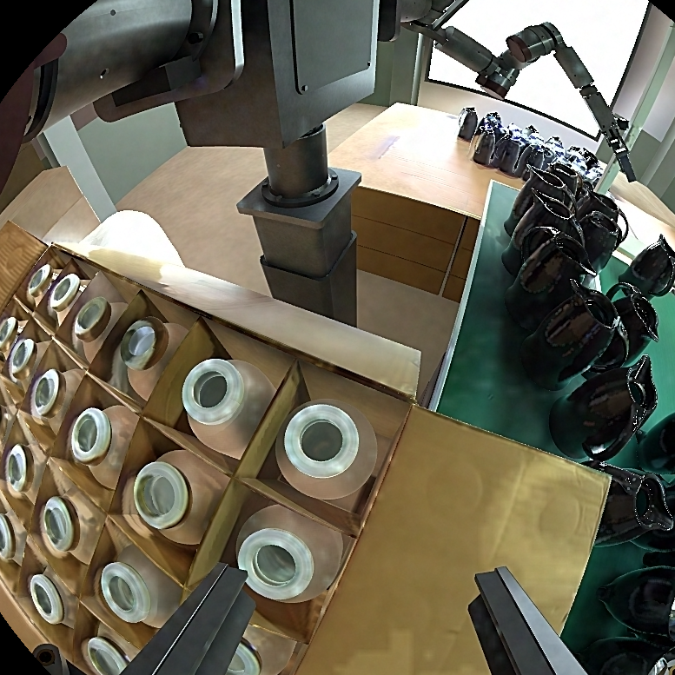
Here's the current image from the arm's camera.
Operator: What's the z-distance of the black kettle shell @ column 547, row 351 from the camera (cm)?
Robot: Looking through the camera, the black kettle shell @ column 547, row 351 is about 43.7 cm away.
Operator: How much distance separates the camera from the black jug @ column 618, row 407 (cm)?
Robot: The black jug @ column 618, row 407 has a depth from the camera of 29.8 cm.
Operator: Ranking the glass liner @ column 334, row 430 and the surface at column 515, row 556 by distance from the camera, which comes out farther?
Robot: Between the glass liner @ column 334, row 430 and the surface at column 515, row 556, the one lying at greater depth is the glass liner @ column 334, row 430.
Operator: Seen from the camera, which is farther off, the surface at column 244, row 134 or the surface at column 181, row 539?
Robot: Between the surface at column 181, row 539 and the surface at column 244, row 134, the one that lies farther from the camera is the surface at column 244, row 134.
Operator: How far off is the glass liner @ column 334, row 430 from the surface at column 651, row 318 (cm)?
Robot: A string stretched from the surface at column 651, row 318 to the glass liner @ column 334, row 430 would measure 59.3 cm.
Operator: what is distance of the surface at column 197, row 530 to the camera
Answer in cm.
Robot: The z-distance from the camera to the surface at column 197, row 530 is 21.9 cm.
Operator: What depth would a depth sensor at the camera report for the surface at column 155, row 459 (cm)?
Robot: In camera coordinates, the surface at column 155, row 459 has a depth of 26.7 cm.
Operator: The surface at column 651, row 318 and the surface at column 348, row 38: which one is nearer to the camera?
Robot: For the surface at column 651, row 318 versus the surface at column 348, row 38, closer to the camera is the surface at column 348, row 38.
